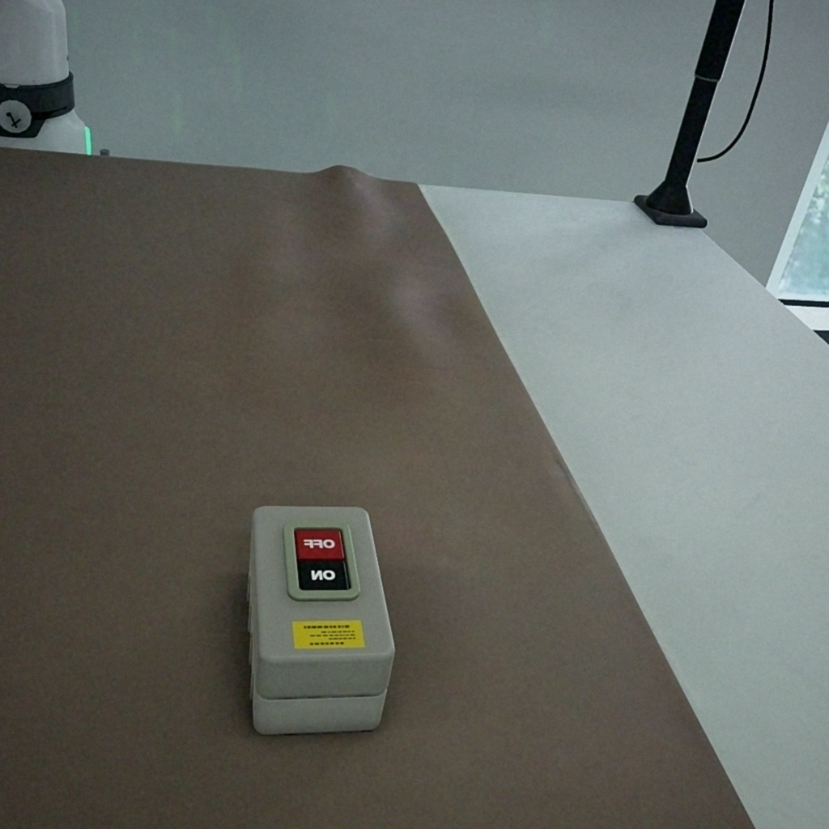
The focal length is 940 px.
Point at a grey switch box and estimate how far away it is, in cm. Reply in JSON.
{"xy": [329, 622], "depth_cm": 39.3}
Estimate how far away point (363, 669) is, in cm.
38.4
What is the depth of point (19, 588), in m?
0.448
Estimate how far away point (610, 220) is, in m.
1.026
